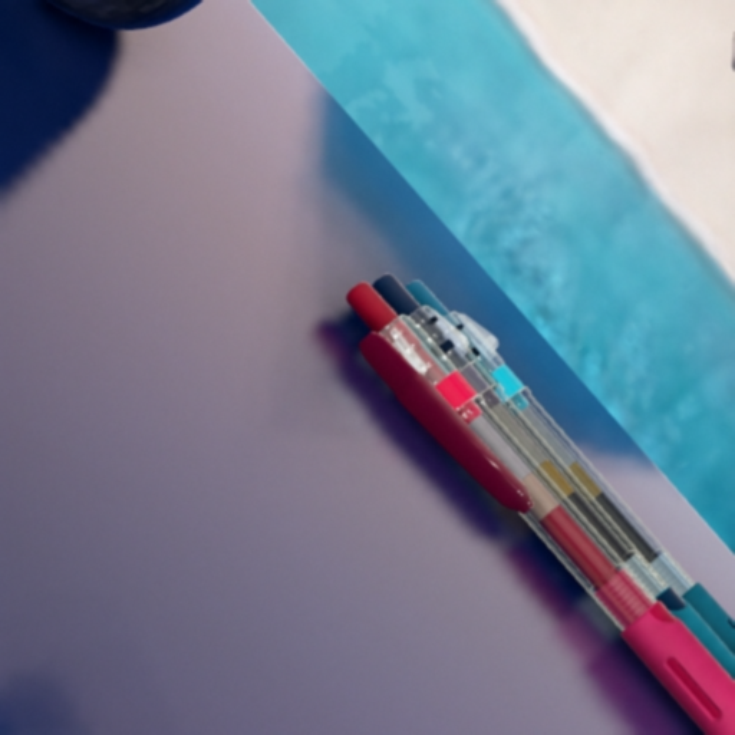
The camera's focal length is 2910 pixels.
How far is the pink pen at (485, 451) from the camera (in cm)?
58.2
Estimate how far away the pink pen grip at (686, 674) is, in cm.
56.2
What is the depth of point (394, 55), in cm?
76.7
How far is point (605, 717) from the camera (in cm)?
54.1
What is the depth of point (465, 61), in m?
0.76
